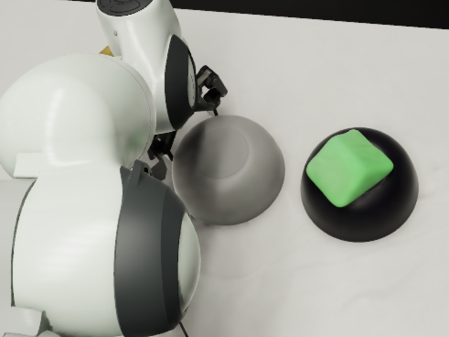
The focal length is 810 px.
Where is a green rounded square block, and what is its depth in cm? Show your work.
Location: (348, 157)
Edges: (322, 192), (371, 143)
Span in pixels = sqrt((371 - 322)^2 + (192 - 143)^2) = 69 px
Real span: about 9.5 cm
Distance = focal length * real span / span in pixels = 810 * 9.5 / 69 = 111.5 cm
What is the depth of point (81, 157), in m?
0.56
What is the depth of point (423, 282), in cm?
108.9
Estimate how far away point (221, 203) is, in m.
1.12
